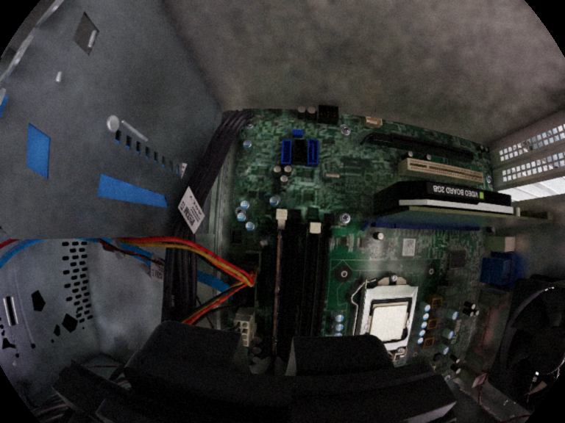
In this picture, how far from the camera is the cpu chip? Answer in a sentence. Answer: It's roughly 13.5 centimetres from the lens.
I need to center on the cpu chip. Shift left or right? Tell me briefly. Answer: Right, that's it.
